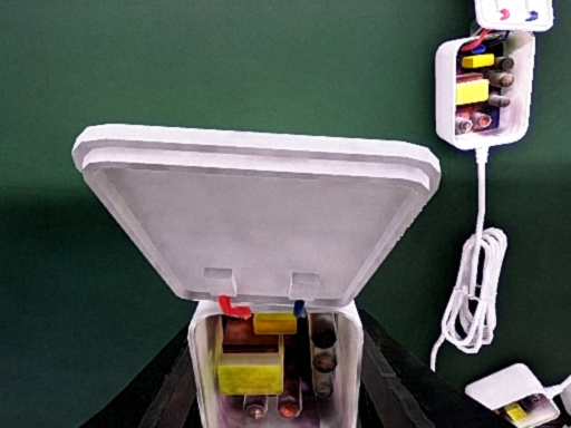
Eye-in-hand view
### In terms of depth, which comes first from the camera: the white adapter located at 339,213 or the spot at pixel 478,90?
white adapter located at 339,213

### How far is the spot at pixel 21,421 beyond the spot at pixel 512,255 as seen from the camera? Measure in meters. Digits only.
0.059

### Estimate the distance from the camera to the spot at pixel 224,6. Measure in meters. Digits only.
0.171

### Is the spot at pixel 84,338 more distant from the camera than 0.5 m? Yes or no?
no

